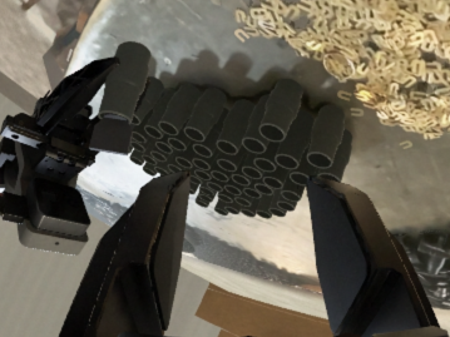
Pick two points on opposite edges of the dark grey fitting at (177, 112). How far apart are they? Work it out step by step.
Physical size ≈ 5.3 cm
Edges: (167, 133), (191, 85)
Apparent size = √((191 − 167)² + (133 − 85)²) = 54 px
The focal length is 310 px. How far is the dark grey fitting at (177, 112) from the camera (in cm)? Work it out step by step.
Distance = focal length × physical size / apparent size = 310 × 5.3 / 54 = 30.4 cm
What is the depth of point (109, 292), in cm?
4.9
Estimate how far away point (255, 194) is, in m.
0.345
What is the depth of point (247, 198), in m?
0.362
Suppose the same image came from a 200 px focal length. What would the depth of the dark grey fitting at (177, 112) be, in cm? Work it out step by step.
Distance = focal length × physical size / apparent size = 200 × 5.3 / 54 = 19.6 cm
